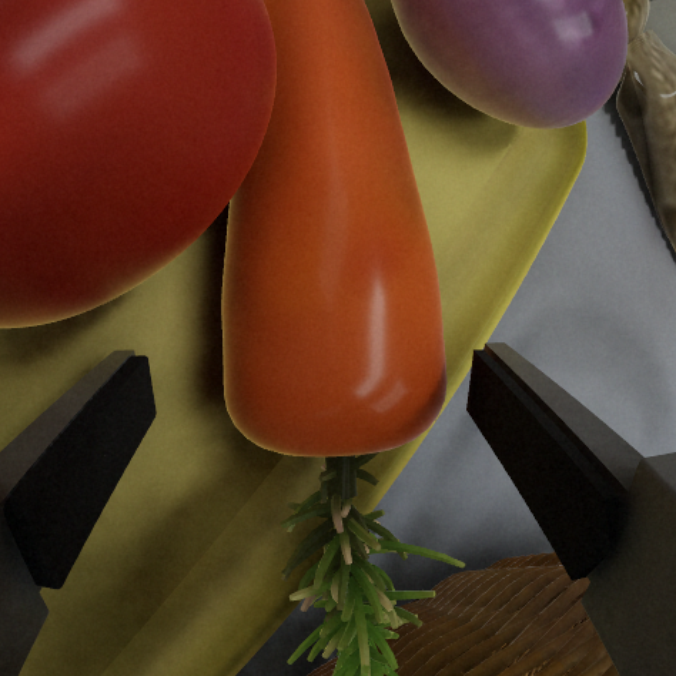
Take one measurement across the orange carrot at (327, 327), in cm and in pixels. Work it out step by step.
Actual size ≈ 3.9 cm
Edges: (222, 337), (442, 317)
Size in pixels = √((442 − 222)² + (337 − 317)²) = 221 px
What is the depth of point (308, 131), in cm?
7.8
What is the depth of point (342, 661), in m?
0.079
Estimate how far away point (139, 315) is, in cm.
10.0
